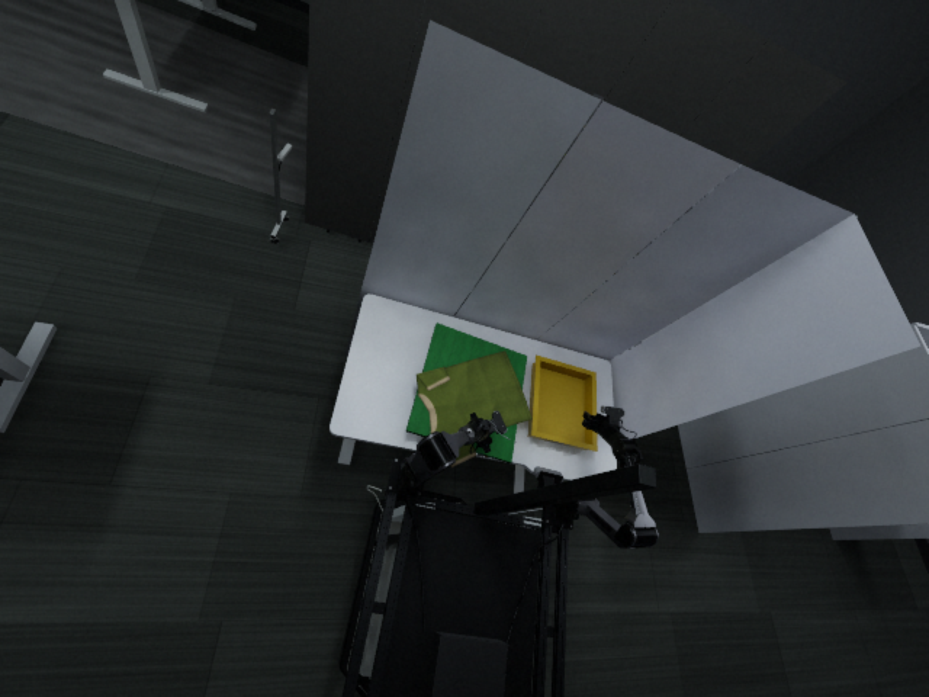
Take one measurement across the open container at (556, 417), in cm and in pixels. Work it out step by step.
True span ≈ 35.7 cm
Edge pixels: (562, 444), (567, 364)
Span in the image = sqrt((567 - 562)^2 + (444 - 364)^2) = 80 px
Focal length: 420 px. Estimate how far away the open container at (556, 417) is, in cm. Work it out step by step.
Depth = focal length * true span / span in the image = 420 * 35.7 / 80 = 187.4 cm
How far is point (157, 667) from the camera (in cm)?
163.6
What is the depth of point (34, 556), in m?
1.65
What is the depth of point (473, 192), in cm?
123.3
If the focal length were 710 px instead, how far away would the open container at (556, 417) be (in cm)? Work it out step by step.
Depth = focal length * true span / span in the image = 710 * 35.7 / 80 = 316.8 cm
